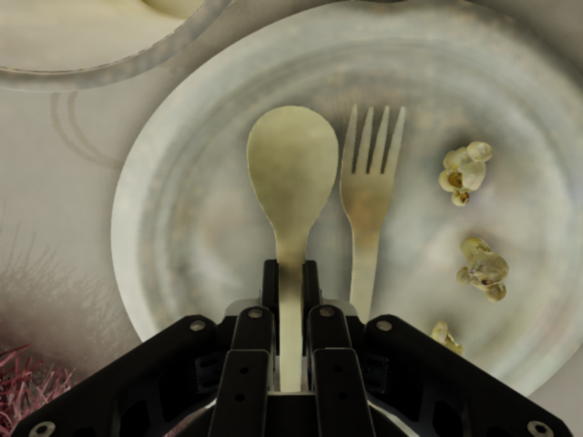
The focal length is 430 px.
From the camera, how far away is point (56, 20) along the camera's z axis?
0.338 feet

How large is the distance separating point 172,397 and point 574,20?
202 millimetres

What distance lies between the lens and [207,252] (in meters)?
0.21

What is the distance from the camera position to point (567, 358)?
0.673 ft

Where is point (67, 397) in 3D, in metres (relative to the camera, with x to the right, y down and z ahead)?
(-0.055, 0.044, 0.106)

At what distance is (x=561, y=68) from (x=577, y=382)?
6.93 inches

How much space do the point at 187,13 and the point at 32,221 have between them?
4.80 inches

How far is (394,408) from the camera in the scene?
0.13 m

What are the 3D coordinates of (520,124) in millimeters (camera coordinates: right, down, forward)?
(92, -38, 173)

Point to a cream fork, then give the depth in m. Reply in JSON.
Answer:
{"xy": [370, 207], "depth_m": 0.191}

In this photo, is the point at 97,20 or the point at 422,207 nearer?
the point at 97,20

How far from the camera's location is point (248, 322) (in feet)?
0.44

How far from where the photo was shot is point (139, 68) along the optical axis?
0.218 ft

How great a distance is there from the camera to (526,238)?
20.2cm

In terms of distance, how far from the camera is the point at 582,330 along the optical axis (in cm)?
19.8

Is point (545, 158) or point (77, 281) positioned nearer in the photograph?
point (545, 158)

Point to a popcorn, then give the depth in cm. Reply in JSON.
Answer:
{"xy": [457, 175], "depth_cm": 17.9}

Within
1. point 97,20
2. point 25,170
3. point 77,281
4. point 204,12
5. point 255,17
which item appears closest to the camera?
point 204,12

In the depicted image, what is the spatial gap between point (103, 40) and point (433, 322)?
0.633ft
